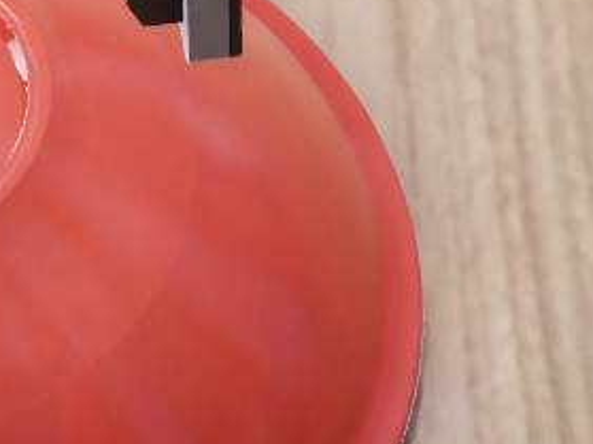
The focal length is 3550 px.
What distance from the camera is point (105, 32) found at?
0.51 metres

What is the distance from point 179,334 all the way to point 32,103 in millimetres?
38

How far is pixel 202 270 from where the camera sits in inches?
19.61

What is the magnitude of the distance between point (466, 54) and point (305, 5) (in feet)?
0.09

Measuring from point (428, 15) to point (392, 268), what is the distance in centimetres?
5.3

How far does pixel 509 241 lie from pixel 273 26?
5.2cm

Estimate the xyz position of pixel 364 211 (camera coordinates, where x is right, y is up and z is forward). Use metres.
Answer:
(0.010, 0.002, 0.535)

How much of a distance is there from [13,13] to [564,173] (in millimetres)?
99

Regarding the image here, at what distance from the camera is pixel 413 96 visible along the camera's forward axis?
56.0 cm

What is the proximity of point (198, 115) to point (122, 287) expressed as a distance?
34 mm

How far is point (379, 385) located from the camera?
52.2 cm

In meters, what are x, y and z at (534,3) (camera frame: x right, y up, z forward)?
(0.038, 0.035, 0.570)

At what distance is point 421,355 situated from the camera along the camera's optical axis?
532 millimetres

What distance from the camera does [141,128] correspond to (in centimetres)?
50.0

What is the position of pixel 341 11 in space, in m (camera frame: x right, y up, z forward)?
(0.007, 0.034, 0.569)

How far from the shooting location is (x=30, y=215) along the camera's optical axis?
483 millimetres

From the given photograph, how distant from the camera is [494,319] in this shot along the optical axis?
536 millimetres

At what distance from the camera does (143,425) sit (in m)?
0.49
